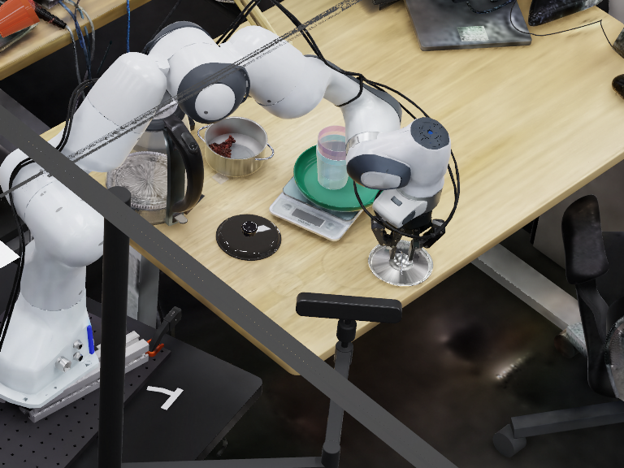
<question>How far off is the office chair near (595,276) from the silver pot near (243,127)? [meters] A rough figure will do.</question>
<answer>0.7 m.</answer>
<question>How far does the camera sit from the silver pot near (243,127)? [meters] A rough figure will do.</question>
<answer>4.6 m.</answer>
<question>Looking at this photo, would you say the office chair near (595,276) is nearer to the camera than the spot at (47,179)?</question>
<answer>No.</answer>
<question>How long would a straight line from the spot at (459,153) to the spot at (345,414) be? [meters] A rough figure will do.</question>
<answer>0.8 m.</answer>
<question>Based on this photo, what's the distance between the spot at (459,81) and the spot at (205,342)? [meters] A rough figure will do.</question>
<answer>0.9 m.</answer>
